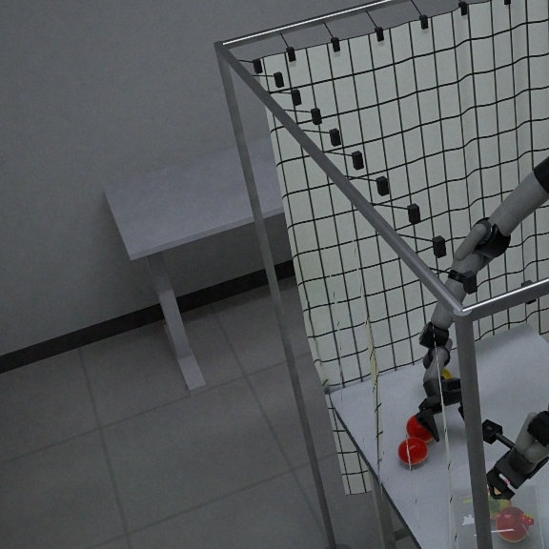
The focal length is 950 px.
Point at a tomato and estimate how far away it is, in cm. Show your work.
Position in the image: (419, 447)
Endpoints: (399, 457), (426, 444)
Span in the image = √((426 - 399)² + (457 - 444)²) = 30 px
Physical span ≈ 7.3 cm
Depth = focal length · physical span / span in the image = 950 · 7.3 / 30 = 231.2 cm
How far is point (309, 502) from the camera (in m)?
3.26
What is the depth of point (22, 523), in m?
3.35
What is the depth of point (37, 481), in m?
3.52
